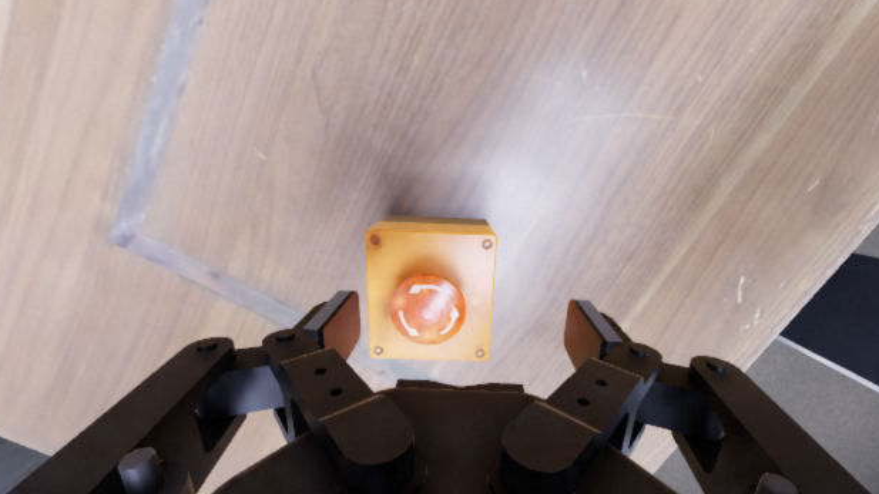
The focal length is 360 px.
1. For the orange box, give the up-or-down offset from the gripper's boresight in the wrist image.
down by 12 millimeters
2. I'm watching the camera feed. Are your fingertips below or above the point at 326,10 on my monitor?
below
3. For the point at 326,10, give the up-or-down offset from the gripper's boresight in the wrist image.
up by 145 millimeters
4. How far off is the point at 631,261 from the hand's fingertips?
167 millimeters
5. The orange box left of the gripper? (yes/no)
yes
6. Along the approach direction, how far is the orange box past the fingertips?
25 millimeters
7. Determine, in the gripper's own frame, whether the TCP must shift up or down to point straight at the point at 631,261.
down
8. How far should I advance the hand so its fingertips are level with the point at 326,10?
113 millimeters
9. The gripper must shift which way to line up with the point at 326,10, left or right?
left
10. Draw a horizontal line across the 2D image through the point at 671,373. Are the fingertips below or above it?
above
